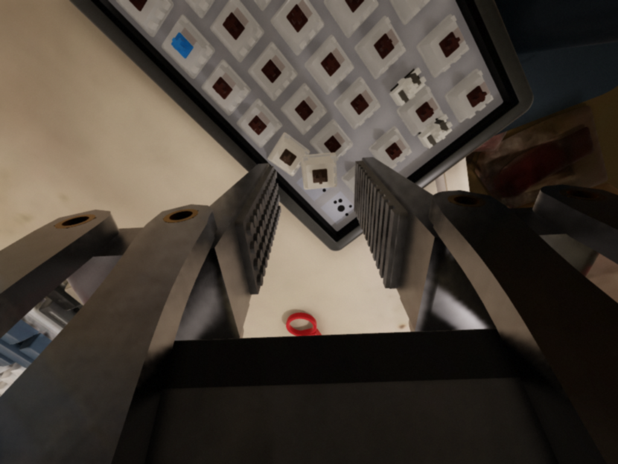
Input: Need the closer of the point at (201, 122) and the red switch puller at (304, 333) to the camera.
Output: the point at (201, 122)
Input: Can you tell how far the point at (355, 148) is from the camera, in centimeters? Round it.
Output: approximately 12 centimeters
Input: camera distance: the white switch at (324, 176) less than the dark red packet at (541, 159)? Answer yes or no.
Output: yes
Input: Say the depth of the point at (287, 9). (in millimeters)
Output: approximately 90 millimeters
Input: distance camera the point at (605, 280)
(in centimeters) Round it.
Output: approximately 33 centimeters
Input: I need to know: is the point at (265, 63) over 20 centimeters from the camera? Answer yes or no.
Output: no
